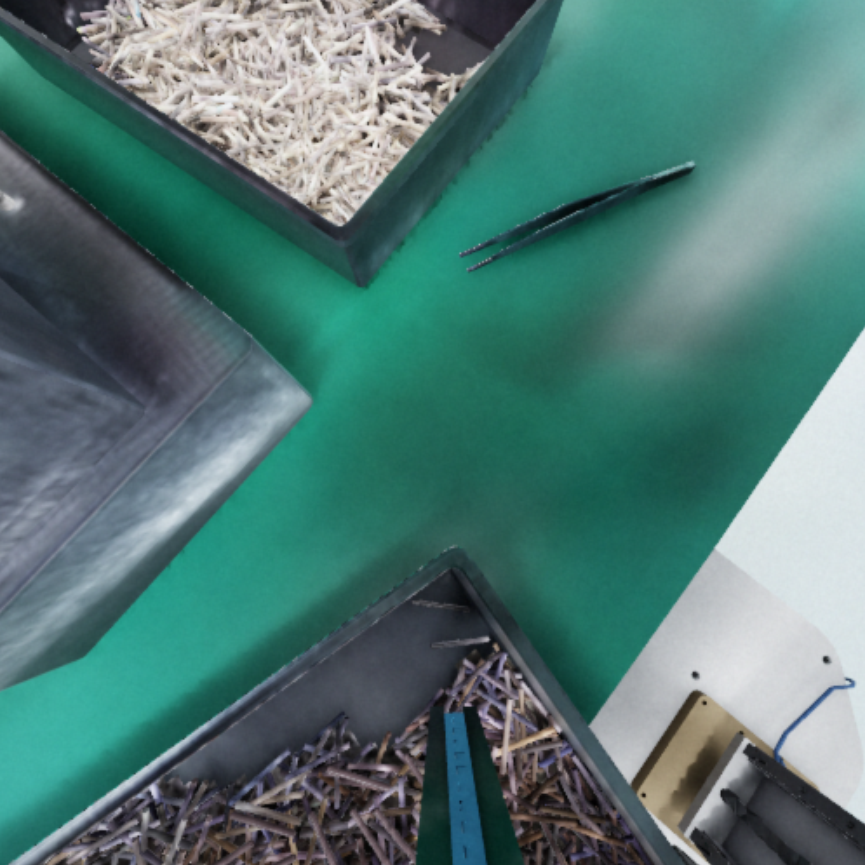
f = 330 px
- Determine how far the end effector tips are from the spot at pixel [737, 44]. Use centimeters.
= 37.3
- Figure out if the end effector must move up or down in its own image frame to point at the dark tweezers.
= up
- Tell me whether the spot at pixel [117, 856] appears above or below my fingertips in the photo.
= below
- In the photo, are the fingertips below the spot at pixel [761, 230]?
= yes
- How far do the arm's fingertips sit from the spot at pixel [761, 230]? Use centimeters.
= 27.1
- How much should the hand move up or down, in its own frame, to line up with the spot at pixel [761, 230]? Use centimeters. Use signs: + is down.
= -20.6
